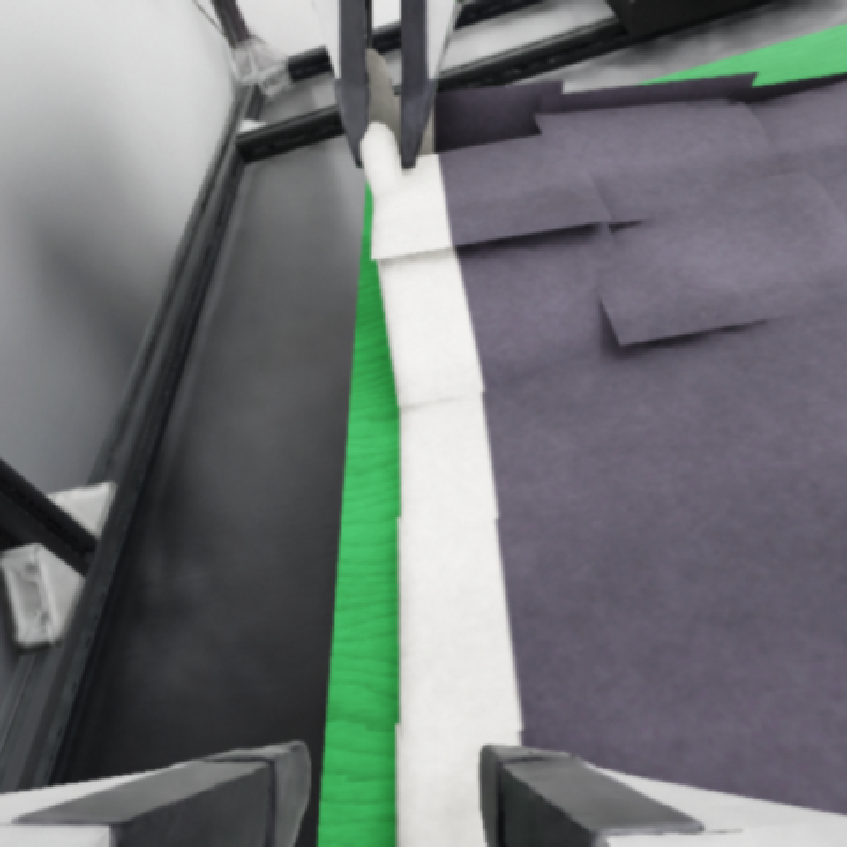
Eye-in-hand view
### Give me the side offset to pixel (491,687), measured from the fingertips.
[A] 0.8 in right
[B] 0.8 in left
A

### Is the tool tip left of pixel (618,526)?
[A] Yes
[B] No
A

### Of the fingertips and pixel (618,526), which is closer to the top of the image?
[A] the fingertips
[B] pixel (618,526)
B

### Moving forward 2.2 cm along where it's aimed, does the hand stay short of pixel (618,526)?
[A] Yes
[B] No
A

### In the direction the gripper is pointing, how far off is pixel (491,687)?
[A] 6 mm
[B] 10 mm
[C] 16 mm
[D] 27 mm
D

